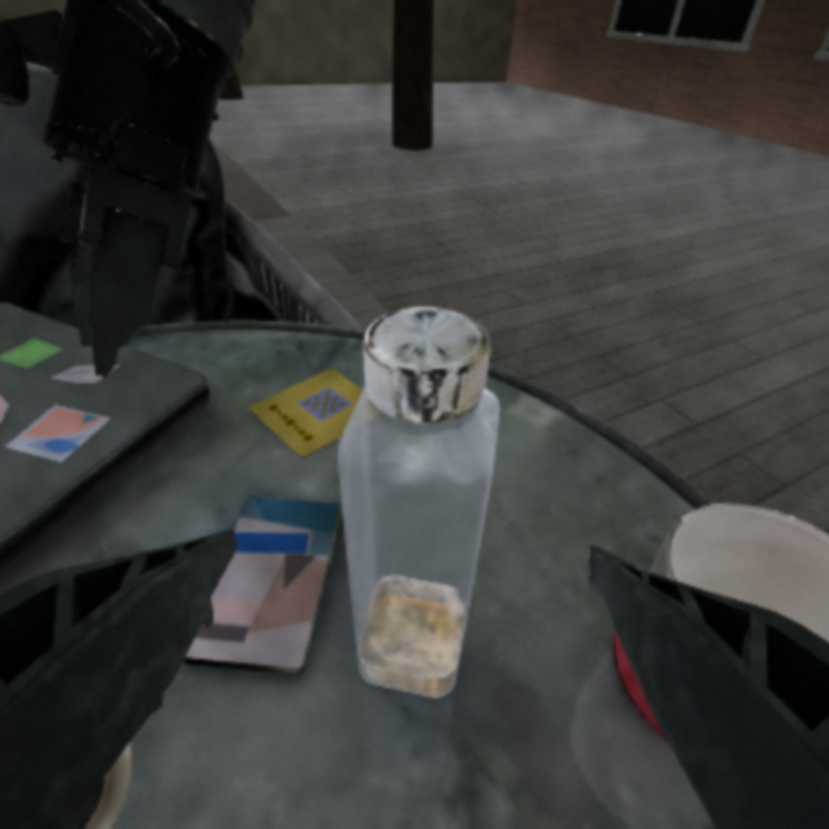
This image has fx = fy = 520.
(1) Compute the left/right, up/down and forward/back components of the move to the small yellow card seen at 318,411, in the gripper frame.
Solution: It's 8.1cm to the left, 2.3cm down and 29.5cm forward.
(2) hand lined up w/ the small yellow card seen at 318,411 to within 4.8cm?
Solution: no
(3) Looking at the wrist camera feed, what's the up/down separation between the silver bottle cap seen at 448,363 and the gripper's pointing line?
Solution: Target offset 4.6cm up.
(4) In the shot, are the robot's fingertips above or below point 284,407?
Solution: In the shot, the robot's fingertips are below point 284,407.
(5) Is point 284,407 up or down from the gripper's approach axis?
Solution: In the gripper's frame, pointing straight at point 284,407 requires the gripper to move down.
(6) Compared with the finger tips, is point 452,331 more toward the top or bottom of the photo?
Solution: Point 452,331 is nearer the top of the photo than the finger tips.
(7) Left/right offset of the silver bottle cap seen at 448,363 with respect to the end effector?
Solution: Probably 1.0cm to the right.
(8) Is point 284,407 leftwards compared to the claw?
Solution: yes
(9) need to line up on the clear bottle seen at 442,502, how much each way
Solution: Move 0.9cm to the right and 0.2cm up.
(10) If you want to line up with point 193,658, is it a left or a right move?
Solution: Hmm, left.
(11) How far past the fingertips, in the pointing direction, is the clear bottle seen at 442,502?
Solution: 3.7cm in the pointing direction.
